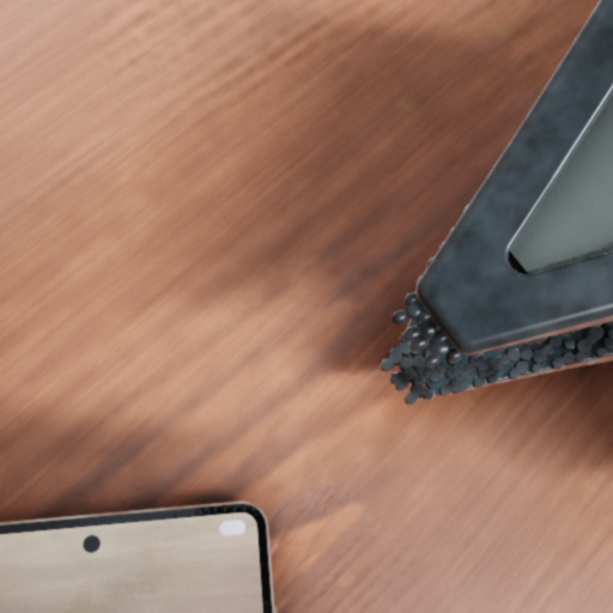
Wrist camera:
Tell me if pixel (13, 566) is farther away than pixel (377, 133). No
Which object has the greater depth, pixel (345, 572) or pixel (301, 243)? Pixel (301, 243)
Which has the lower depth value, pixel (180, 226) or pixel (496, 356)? Pixel (496, 356)
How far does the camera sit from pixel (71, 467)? ~16.9 cm
